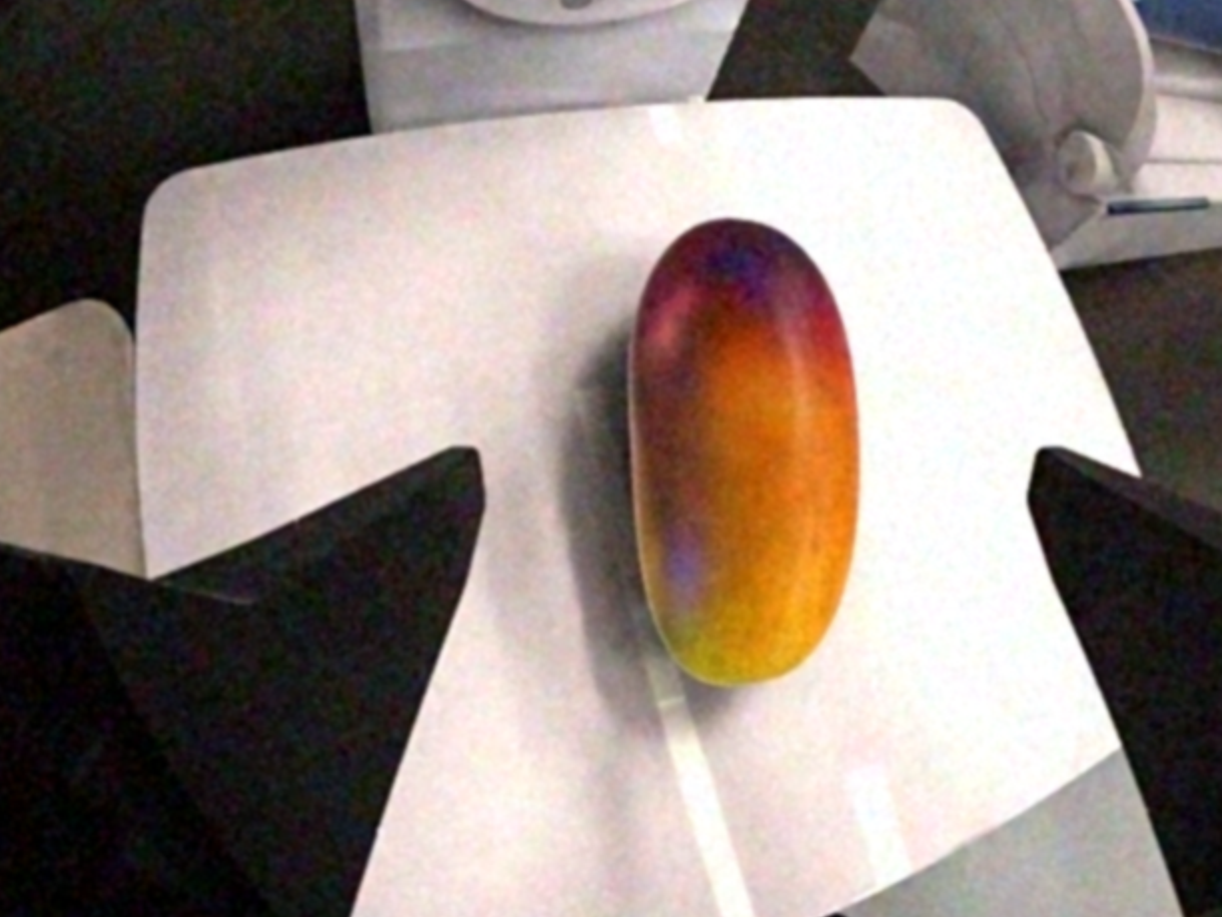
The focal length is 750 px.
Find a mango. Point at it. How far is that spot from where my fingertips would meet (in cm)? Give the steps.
Where the fingertips would meet: pixel (763, 484), depth ≈ 11.1 cm
Mango: pixel (707, 422), depth ≈ 17.9 cm
Forward = object depth - fingertip depth = 17.9 - 11.1 = 6.8 cm
Right of the fingertips ≈ -0.8 cm
Down from the fingertips ≈ -0.4 cm
Total distance = √(forward² + right² + down²) = √(6.8² + (-0.8)² + (-0.4)²) = 6.9 cm
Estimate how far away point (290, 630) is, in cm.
6.0
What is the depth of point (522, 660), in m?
0.193
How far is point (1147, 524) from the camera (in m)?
0.078
